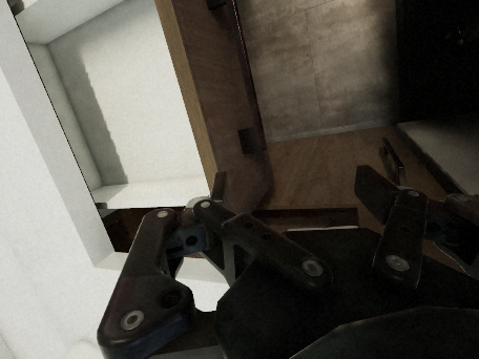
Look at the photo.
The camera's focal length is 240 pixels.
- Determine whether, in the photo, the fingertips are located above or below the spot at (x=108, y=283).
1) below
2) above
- 2)
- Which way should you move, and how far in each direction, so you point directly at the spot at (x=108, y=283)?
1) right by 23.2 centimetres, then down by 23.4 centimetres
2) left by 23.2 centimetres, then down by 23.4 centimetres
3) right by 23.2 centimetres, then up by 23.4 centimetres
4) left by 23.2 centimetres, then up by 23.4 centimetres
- 2)
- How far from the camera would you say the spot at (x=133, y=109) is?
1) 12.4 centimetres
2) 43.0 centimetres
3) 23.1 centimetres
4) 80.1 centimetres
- 2)
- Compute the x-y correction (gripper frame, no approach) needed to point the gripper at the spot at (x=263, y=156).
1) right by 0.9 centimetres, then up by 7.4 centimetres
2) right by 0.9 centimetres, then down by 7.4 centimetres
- 2)
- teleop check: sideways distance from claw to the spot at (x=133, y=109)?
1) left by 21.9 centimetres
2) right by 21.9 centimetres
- 1)
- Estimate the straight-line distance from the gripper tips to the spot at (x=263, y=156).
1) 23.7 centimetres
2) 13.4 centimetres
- 1)
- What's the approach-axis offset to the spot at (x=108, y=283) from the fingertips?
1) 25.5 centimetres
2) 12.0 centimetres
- 2)
